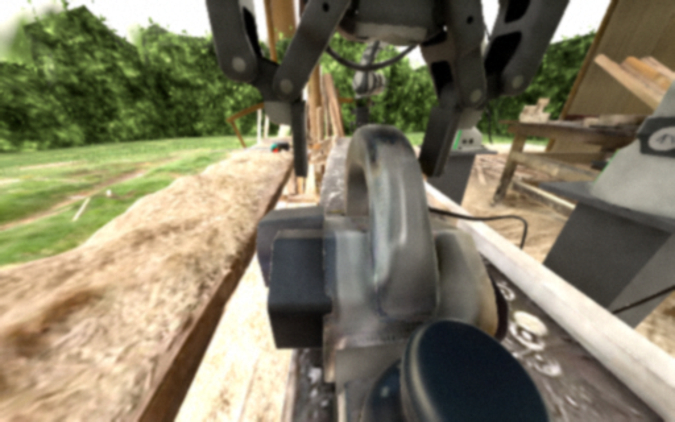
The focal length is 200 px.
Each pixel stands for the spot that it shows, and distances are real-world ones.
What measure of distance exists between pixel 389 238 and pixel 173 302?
22.3cm

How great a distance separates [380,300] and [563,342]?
17.8 cm

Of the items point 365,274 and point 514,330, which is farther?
point 514,330

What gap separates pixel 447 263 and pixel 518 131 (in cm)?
195.3

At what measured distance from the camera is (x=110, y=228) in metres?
0.31

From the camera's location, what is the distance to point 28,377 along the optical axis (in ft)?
0.44

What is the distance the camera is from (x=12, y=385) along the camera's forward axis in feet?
0.42

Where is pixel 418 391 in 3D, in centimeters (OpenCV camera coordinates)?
(2.3, 5.2, 5.7)

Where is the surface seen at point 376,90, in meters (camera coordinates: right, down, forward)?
(0.198, -0.616, 1.022)

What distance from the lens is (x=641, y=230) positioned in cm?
35.4

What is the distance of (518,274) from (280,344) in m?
0.24

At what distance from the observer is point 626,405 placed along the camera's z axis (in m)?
0.13

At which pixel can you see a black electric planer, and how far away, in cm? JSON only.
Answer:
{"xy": [429, 293], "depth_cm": 10.5}

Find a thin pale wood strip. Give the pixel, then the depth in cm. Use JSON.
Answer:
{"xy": [538, 284], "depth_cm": 19.0}

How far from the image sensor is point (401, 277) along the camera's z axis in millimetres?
104

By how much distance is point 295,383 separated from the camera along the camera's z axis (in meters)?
0.14

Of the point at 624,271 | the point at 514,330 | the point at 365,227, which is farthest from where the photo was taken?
the point at 624,271

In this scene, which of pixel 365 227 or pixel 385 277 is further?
pixel 365 227

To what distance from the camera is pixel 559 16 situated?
0.08 m
